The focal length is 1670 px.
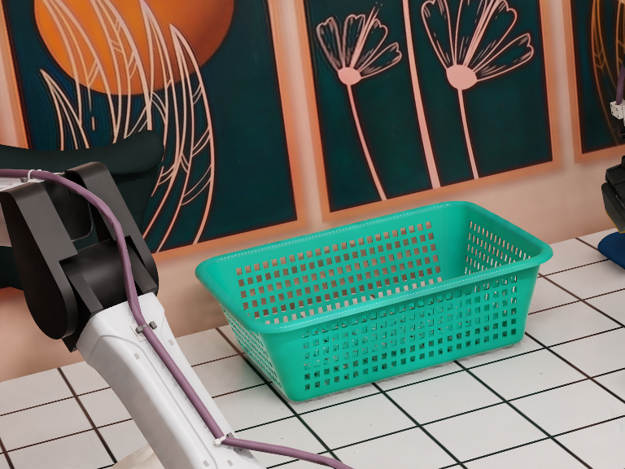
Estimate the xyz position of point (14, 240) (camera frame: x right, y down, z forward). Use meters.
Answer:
(-0.238, 0.005, 1.332)

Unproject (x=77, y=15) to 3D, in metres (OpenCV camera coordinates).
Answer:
(-0.267, -0.248, 1.896)

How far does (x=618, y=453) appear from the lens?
5.279 feet

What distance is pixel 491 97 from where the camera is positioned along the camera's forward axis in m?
2.10

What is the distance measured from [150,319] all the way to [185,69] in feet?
2.26

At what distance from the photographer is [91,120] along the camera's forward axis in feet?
6.34

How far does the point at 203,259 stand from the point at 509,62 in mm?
458

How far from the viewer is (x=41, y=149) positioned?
1923 millimetres

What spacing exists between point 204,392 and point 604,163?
1.02m

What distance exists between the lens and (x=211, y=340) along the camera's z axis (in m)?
2.01

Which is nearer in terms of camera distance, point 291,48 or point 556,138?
point 291,48

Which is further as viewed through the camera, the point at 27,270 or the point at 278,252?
the point at 278,252

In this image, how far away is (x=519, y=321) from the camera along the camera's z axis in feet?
6.12

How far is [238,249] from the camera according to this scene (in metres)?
2.04

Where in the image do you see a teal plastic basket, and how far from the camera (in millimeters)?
(286, 373), 1783 millimeters

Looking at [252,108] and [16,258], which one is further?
[252,108]

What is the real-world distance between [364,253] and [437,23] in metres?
0.30

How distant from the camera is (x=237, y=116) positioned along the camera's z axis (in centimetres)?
199.3
